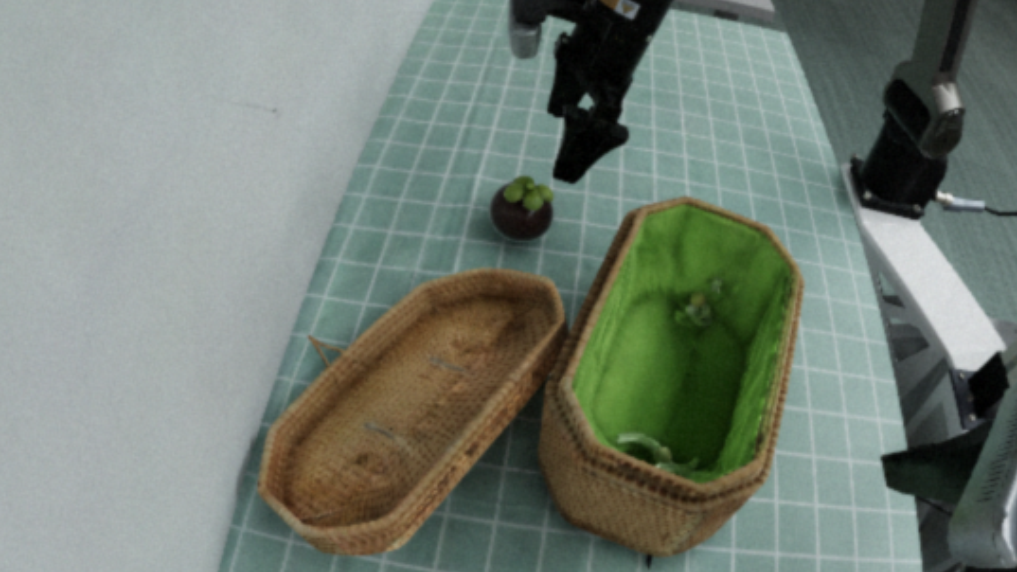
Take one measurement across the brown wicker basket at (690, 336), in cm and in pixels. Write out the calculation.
Real size ≈ 16.3 cm
Edges: (568, 336), (780, 429)
Apparent size = √((780 − 568)² + (429 − 336)²) = 232 px
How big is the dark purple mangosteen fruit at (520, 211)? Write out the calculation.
Real size ≈ 6.4 cm
Edges: (520, 176), (520, 242)
Apparent size = 242 − 176 = 66 px
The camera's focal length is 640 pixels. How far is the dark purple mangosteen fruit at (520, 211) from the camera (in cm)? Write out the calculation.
Depth = focal length × real size ÷ apparent size = 640 × 6.4 ÷ 66 = 62.1 cm
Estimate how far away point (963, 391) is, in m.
0.55
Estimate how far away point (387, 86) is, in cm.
76.8
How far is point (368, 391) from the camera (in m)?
0.52
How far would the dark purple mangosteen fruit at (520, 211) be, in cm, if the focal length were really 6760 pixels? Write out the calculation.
Depth = focal length × real size ÷ apparent size = 6760 × 6.4 ÷ 66 = 655.5 cm
